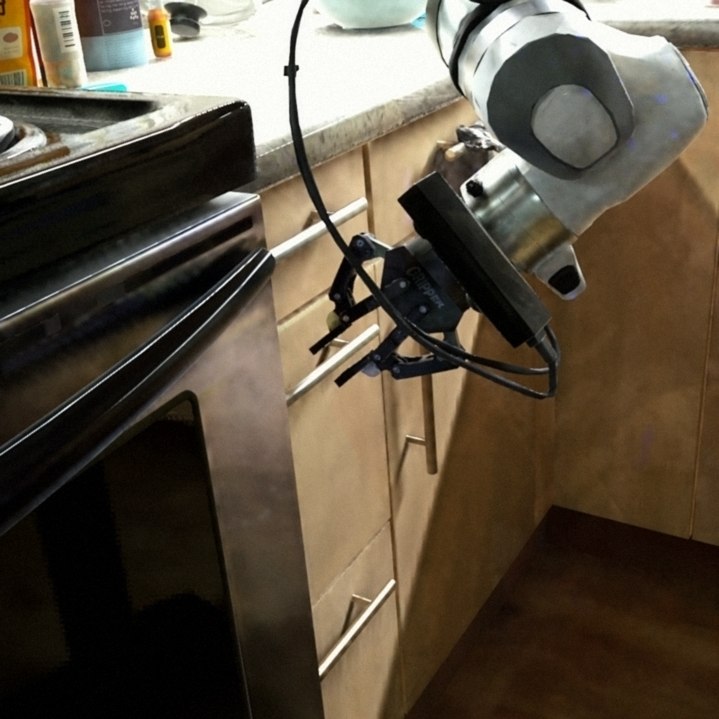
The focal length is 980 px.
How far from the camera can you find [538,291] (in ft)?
4.448

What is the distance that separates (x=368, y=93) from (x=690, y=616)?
1005mm

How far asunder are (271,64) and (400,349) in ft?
1.092

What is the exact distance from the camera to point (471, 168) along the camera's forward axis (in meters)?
1.056

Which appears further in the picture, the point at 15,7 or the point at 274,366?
the point at 15,7

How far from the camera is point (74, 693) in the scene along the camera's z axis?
497 millimetres

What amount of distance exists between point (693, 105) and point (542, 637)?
98.2 centimetres

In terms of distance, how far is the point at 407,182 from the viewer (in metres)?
0.974

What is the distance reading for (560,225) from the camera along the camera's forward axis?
71.4 cm

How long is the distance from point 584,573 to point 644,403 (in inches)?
13.00

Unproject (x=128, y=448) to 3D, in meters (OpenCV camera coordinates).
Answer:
(-0.119, 0.046, 0.502)

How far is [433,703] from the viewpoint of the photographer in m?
1.346

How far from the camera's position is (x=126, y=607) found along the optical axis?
52.2 centimetres

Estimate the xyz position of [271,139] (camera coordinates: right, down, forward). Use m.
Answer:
(-0.066, -0.164, 0.731)

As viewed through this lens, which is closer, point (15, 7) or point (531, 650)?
point (15, 7)

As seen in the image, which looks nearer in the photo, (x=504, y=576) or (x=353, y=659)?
(x=353, y=659)

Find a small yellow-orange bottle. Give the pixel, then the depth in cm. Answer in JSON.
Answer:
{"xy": [157, 41], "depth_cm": 112.7}

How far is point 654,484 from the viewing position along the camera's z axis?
1469 millimetres
